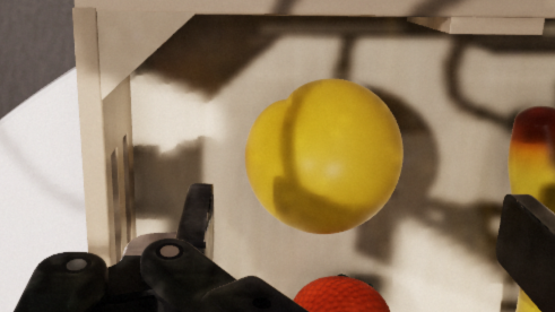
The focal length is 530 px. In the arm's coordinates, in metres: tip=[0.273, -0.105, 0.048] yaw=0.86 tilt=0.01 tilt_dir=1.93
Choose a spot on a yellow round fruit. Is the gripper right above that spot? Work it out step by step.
Yellow round fruit: at (354, 143)
Going straight down, the gripper lands at: (338, 181)
Error right in the picture ≈ 0.005 m
Error up in the picture ≈ 0.012 m
Picture right, in the arm's axes = (cos(yaw), sin(yaw)) = (cos(0.86), sin(0.86)) = (0.652, 0.758)
Picture up, in the arm's axes = (-sin(yaw), cos(yaw)) = (-0.758, 0.652)
Move = error right × picture right + error up × picture up = 0.005 × (0.652, 0.758) + 0.012 × (-0.758, 0.652) = (-0.006, 0.012) m
New position = tip + move = (0.273, -0.105) + (-0.006, 0.012) = (0.267, -0.093) m
Distance to move = √((-0.006)² + 0.012²) = 0.013 m
Lined up (within 0.02 m)? 0.013 < 0.02, so yes
